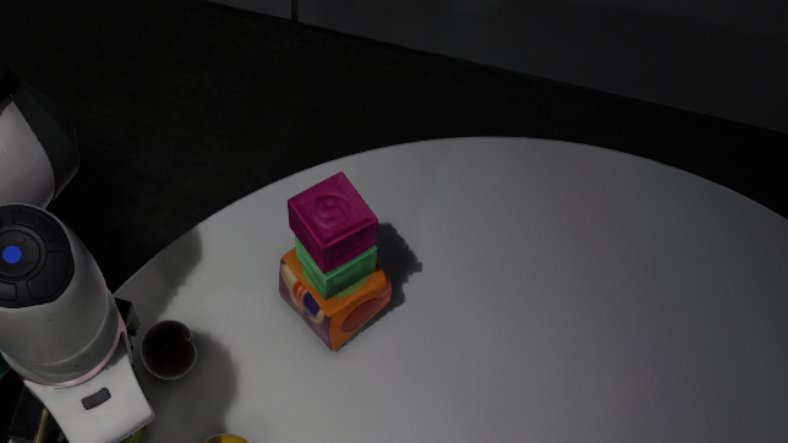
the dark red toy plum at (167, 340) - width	4.9 cm.
